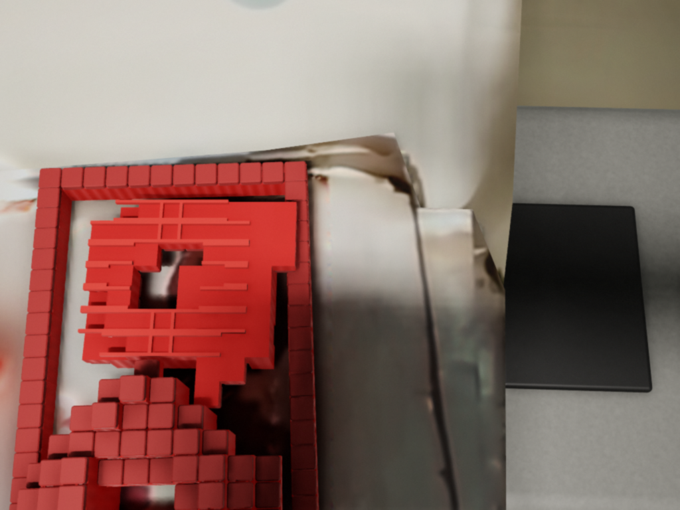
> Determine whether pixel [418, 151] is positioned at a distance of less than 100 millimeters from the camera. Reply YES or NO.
NO.
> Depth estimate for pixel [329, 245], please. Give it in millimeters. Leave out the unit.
259
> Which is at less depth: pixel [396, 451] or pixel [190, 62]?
pixel [396, 451]
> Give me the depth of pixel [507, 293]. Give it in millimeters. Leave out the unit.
799
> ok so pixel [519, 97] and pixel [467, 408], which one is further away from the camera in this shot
pixel [519, 97]
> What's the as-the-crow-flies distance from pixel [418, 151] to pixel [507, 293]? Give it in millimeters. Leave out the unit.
549
